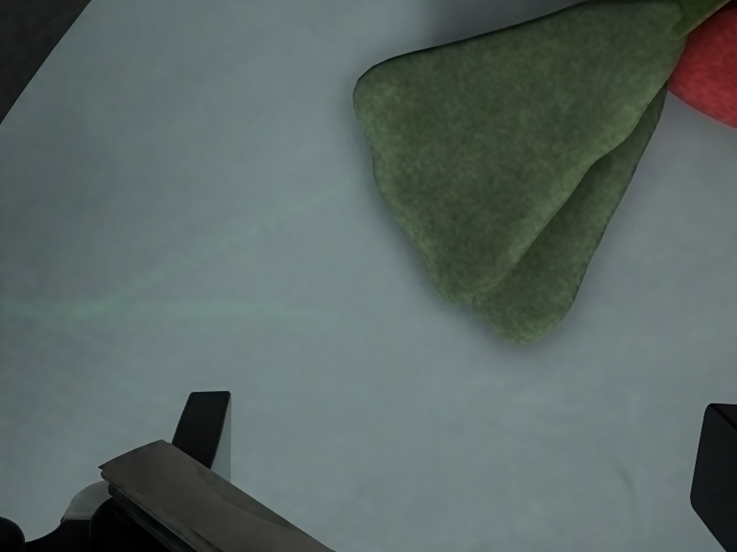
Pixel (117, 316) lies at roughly 250 millimeters from the camera.
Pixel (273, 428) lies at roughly 251 millimeters from the camera.
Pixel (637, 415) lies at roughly 257 millimeters from the camera.
